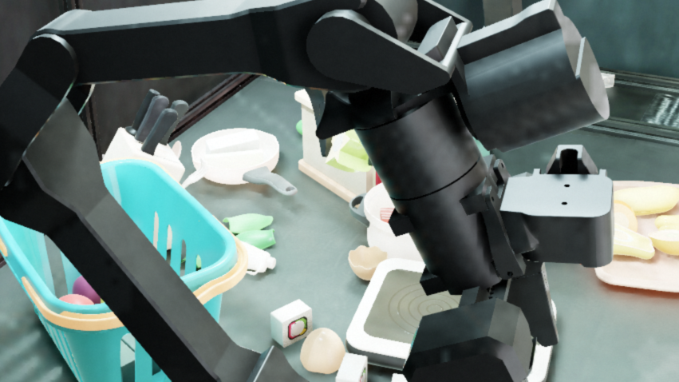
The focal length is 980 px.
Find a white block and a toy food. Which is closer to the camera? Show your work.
White block: pixel (285, 332), depth ≈ 94.4 cm
Toy food: pixel (638, 242), depth ≈ 105.1 cm
Compare the depths: 94.4 < 105.1
Answer: white block
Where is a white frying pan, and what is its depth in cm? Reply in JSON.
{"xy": [238, 175], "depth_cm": 121.9}
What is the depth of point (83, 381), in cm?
87.0
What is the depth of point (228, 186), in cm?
124.3
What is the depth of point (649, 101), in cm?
141.7
